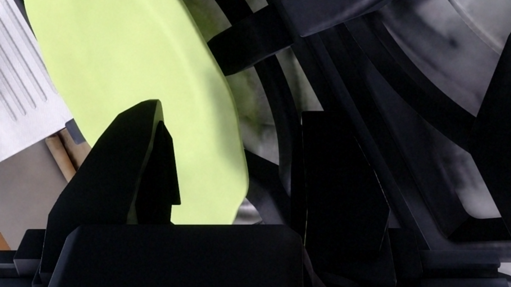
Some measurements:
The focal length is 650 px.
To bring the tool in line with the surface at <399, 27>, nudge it right.
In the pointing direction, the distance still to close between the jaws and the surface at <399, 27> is 11 millimeters.
